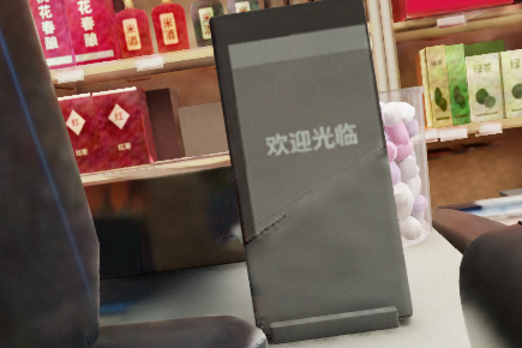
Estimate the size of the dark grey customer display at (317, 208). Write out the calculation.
Physical size ~ 17.4 cm
Opposite edges: (285, 4), (337, 335)
Apparent size = sqrt((337 - 285)**2 + (335 - 4)**2) = 335 px
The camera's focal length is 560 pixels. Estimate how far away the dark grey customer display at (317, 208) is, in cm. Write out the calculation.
Depth = focal length * physical size / apparent size = 560 * 17.4 / 335 = 29.1 cm
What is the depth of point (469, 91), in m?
1.776
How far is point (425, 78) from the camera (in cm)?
182.1
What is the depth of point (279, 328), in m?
0.287
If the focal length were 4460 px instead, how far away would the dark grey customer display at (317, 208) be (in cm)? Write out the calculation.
Depth = focal length * physical size / apparent size = 4460 * 17.4 / 335 = 231.7 cm
